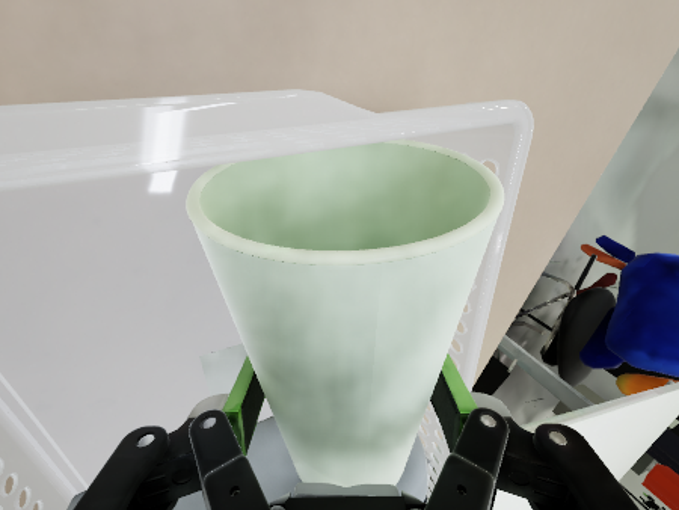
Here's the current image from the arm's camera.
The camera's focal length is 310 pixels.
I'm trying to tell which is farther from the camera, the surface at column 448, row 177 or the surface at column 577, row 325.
the surface at column 577, row 325

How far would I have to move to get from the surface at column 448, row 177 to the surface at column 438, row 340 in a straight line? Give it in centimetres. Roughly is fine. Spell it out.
six centimetres

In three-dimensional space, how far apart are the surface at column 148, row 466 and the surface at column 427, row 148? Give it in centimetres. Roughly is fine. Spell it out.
fourteen centimetres

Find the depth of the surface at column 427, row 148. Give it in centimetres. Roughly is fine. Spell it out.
eleven centimetres

